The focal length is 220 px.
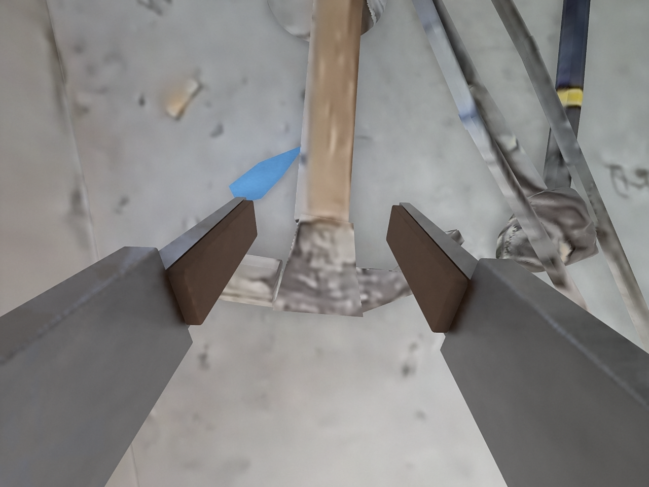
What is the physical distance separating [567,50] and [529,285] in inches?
7.56

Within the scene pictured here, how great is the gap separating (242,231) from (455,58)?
0.403 feet

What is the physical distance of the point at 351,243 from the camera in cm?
10.4

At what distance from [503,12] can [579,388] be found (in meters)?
0.18

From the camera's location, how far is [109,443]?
0.03 metres

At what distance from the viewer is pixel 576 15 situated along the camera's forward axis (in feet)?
0.43

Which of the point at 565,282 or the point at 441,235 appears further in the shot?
the point at 565,282

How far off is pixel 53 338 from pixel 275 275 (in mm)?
77

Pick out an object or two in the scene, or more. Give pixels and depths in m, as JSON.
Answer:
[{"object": "long narrow strips", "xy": [450, 69], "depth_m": 0.102}, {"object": "small blue plastic scrap", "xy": [248, 187], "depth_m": 0.129}]

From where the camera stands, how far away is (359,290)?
0.338 ft

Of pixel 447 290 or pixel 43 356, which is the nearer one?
pixel 43 356

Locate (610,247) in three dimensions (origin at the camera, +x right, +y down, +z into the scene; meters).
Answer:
(0.147, 0.002, 0.114)

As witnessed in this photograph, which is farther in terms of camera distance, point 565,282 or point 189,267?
point 565,282

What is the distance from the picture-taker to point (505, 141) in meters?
0.12

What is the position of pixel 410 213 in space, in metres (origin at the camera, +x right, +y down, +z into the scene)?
(0.029, -0.010, 0.074)

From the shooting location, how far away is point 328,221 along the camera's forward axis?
105mm

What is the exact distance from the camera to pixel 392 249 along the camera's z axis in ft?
0.27

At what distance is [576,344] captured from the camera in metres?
0.03
